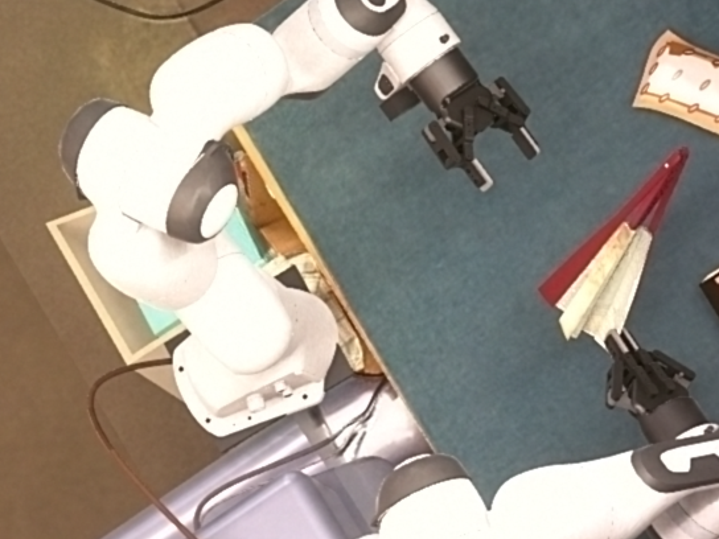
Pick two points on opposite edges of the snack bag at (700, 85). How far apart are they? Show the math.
Real span ≈ 9.1 cm
Opposite edges: (687, 120), (713, 54)
Apparent span = √((713 - 687)² + (120 - 54)²) = 71 px
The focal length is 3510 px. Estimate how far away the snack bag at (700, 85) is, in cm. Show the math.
Distance = focal length × real span / apparent span = 3510 × 9.1 / 71 = 449.9 cm
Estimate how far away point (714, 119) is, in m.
4.44
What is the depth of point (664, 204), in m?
4.10
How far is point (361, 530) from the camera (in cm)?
462.1
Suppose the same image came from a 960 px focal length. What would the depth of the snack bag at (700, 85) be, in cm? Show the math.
Distance = focal length × real span / apparent span = 960 × 9.1 / 71 = 123.0 cm
